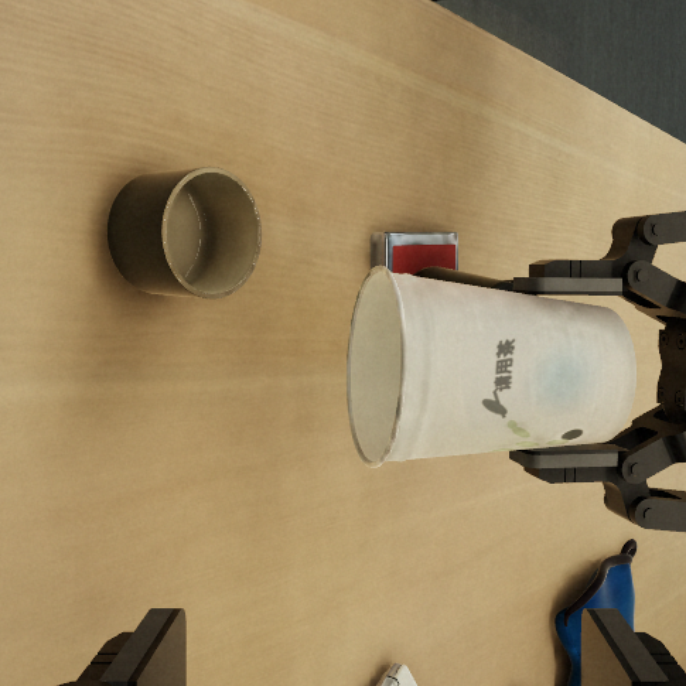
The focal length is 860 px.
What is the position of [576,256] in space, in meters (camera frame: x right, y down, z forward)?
(0.203, -0.075, 0.741)

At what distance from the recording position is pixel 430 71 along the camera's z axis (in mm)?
552

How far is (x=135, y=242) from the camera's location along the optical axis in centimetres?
36.2

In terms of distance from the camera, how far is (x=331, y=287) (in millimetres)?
492

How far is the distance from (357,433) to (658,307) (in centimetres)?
13.1

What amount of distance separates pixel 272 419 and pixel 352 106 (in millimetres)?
185

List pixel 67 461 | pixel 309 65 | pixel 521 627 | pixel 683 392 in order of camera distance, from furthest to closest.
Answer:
pixel 521 627, pixel 309 65, pixel 67 461, pixel 683 392

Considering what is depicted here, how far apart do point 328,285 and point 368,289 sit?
157 mm

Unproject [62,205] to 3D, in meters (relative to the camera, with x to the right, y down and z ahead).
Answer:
(-0.115, -0.057, 0.358)

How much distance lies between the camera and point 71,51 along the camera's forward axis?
35.5 centimetres

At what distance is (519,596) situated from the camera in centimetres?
70.0

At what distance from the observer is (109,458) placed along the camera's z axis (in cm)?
38.6

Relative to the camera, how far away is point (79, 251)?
0.366 metres

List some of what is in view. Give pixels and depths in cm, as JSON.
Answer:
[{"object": "white paper cup", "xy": [536, 393], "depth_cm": 30.0}, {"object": "small cup", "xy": [197, 253], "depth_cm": 40.7}]

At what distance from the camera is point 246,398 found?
447 mm

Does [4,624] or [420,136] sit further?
[420,136]

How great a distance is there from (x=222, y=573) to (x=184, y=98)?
0.234 metres

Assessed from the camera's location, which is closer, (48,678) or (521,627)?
(48,678)
